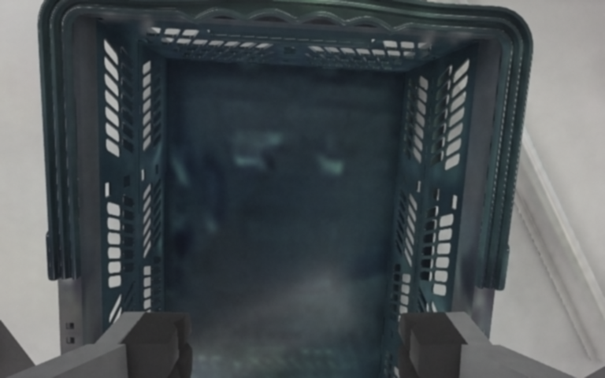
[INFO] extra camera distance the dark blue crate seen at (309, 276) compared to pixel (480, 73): 150 millimetres.
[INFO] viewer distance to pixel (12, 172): 337 millimetres.
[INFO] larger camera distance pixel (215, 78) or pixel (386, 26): Pixel (215, 78).
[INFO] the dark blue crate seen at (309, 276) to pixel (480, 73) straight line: 212 millimetres.
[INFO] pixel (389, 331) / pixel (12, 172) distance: 321 millimetres.
